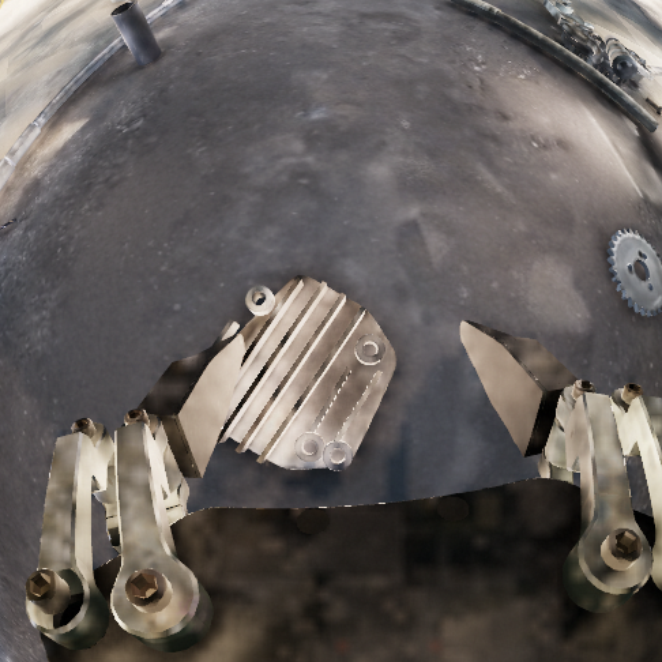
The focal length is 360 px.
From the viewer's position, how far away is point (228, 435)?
15.1 cm

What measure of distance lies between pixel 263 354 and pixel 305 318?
2.6cm

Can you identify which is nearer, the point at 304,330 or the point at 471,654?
the point at 471,654

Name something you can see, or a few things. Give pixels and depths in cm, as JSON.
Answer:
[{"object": "finned cover", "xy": [330, 379], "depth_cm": 15.6}, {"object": "long dark bar", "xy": [647, 120], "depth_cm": 20.0}, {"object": "grey sprocket", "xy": [655, 296], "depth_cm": 16.9}, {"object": "dark deep socket", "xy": [136, 32], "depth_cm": 20.3}]

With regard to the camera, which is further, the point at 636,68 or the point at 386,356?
the point at 636,68

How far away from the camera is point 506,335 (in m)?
0.100

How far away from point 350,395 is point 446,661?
0.130m

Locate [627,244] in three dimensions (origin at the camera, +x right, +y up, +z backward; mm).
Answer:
(201, 57, -178)

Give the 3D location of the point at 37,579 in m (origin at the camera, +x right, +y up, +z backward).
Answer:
(-0.033, -0.028, -0.023)

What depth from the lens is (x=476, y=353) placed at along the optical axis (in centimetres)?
11.3

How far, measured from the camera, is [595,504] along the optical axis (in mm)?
33

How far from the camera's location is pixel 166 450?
0.069 meters

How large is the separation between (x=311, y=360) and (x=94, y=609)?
0.136 m

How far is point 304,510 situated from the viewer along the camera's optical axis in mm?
47

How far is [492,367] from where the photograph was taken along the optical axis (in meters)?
0.100

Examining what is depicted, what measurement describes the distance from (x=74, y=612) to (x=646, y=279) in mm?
299

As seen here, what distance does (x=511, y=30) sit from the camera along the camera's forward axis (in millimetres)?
237

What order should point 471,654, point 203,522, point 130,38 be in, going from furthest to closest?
point 130,38 > point 203,522 > point 471,654
